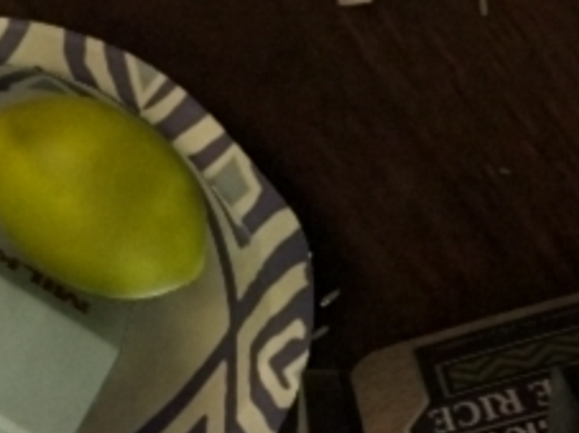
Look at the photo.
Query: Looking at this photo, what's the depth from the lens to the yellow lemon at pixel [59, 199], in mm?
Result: 277 mm.
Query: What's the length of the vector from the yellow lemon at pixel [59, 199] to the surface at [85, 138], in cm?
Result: 1.5 cm.
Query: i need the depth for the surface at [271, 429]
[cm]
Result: 31.7 cm.
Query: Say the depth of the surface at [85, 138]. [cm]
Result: 27.9 cm.
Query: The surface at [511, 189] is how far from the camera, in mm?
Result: 338 mm.
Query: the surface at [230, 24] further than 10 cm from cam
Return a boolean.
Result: True
